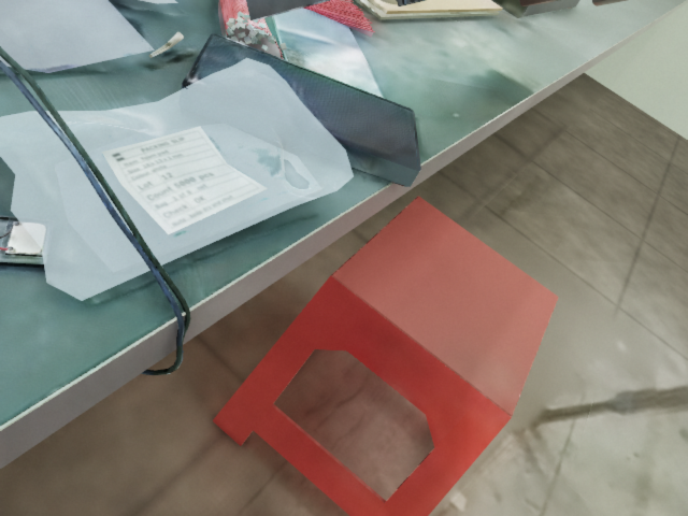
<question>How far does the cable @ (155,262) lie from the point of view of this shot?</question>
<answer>20.3 cm</answer>
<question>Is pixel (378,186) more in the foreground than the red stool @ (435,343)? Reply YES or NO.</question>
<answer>YES</answer>
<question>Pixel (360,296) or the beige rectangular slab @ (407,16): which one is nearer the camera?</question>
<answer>the beige rectangular slab @ (407,16)</answer>
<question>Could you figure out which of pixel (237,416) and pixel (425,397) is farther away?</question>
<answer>pixel (237,416)</answer>
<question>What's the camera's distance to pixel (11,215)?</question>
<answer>21.3 cm</answer>
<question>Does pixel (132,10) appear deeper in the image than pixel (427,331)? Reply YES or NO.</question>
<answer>NO</answer>
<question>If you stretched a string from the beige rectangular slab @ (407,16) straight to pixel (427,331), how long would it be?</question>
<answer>39.5 cm</answer>
